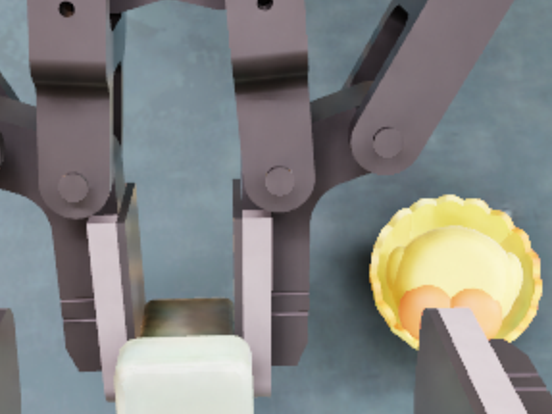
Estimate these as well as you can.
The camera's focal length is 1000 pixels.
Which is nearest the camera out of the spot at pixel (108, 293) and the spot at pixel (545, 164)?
The spot at pixel (108, 293)

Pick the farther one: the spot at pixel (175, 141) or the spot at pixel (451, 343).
The spot at pixel (175, 141)

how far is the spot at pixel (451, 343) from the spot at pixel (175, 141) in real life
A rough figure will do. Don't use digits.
Eighteen centimetres

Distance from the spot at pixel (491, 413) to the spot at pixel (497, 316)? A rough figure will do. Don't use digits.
Thirteen centimetres

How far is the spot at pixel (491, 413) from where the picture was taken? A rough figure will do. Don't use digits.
Thirteen centimetres

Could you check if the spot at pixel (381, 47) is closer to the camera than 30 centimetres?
Yes

